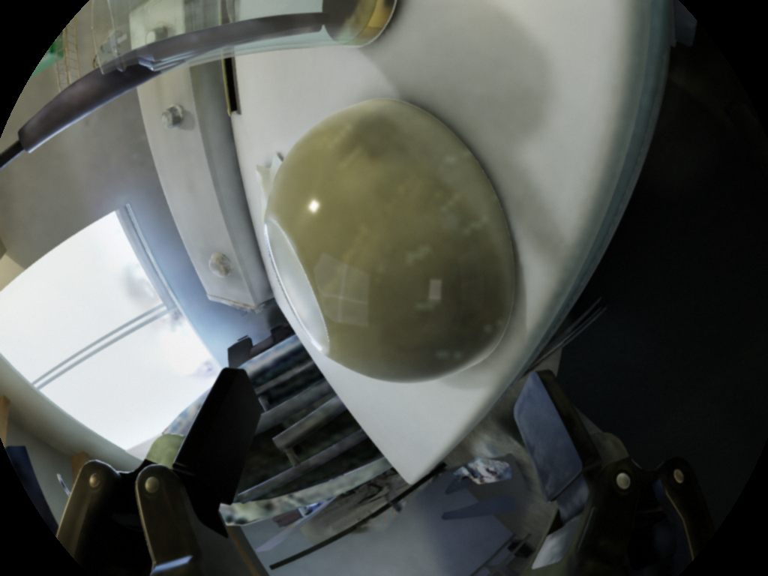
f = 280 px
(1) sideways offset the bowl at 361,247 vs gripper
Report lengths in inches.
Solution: left 0.3 in
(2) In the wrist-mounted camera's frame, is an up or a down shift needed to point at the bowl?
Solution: up
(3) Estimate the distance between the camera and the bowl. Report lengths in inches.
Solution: 3.1 in
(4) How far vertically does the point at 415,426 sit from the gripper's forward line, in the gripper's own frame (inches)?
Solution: down 5.8 in
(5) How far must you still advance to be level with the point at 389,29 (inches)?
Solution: 1.8 in
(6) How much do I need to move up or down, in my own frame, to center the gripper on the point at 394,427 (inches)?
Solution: down 7.7 in
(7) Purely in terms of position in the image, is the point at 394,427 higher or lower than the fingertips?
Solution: lower
